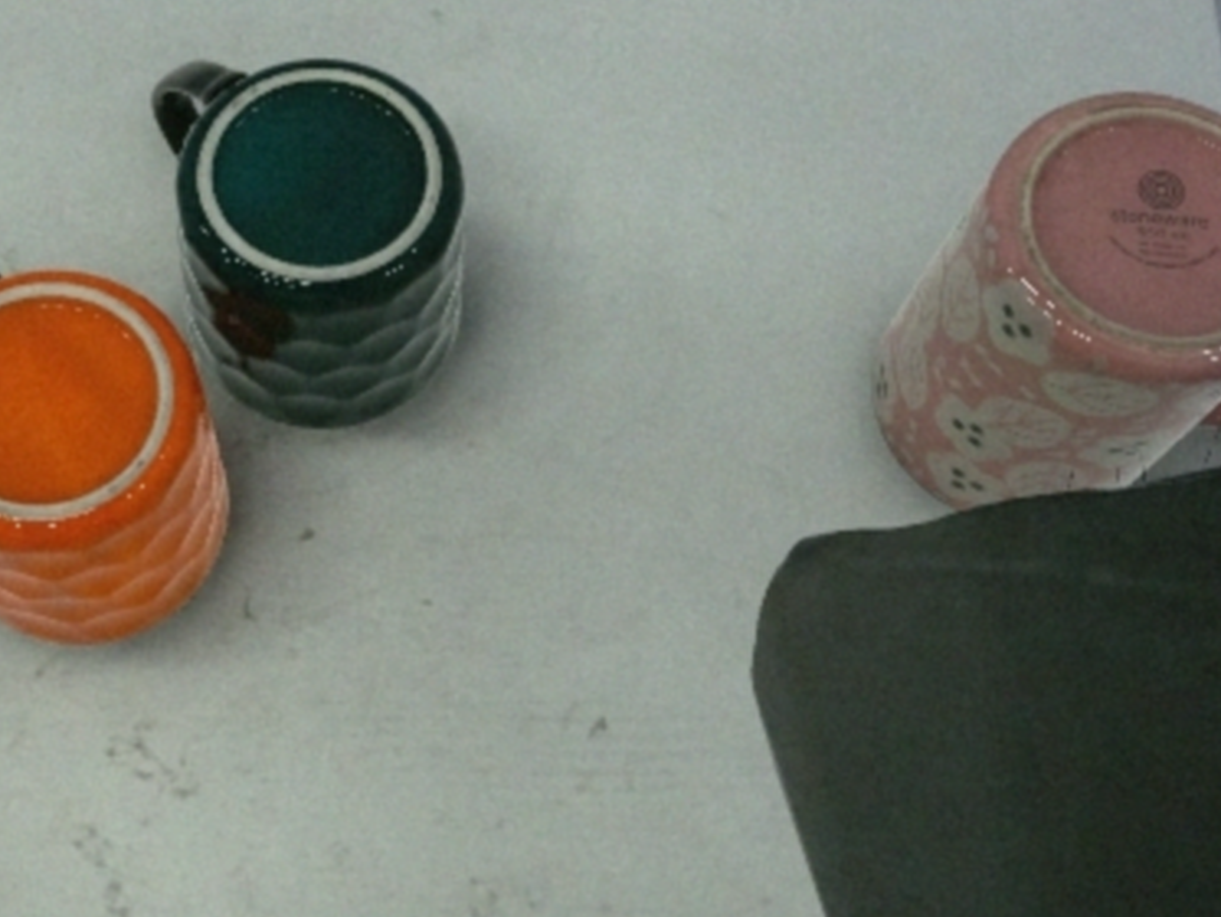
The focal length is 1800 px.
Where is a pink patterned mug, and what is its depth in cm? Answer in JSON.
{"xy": [1019, 325], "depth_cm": 47.3}
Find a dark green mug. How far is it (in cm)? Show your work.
Position in the image: (342, 201)
Edge pixels: (307, 59), (307, 428)
Apparent span = 428 - 59 = 369 px
Physical span ≈ 11.5 cm
Depth = focal length · physical span / apparent span = 1800 · 11.5 / 369 = 56.1 cm
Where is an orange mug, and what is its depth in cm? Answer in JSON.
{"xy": [57, 388], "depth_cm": 48.9}
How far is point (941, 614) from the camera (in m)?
0.097
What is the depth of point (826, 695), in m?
0.114
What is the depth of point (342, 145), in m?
0.518
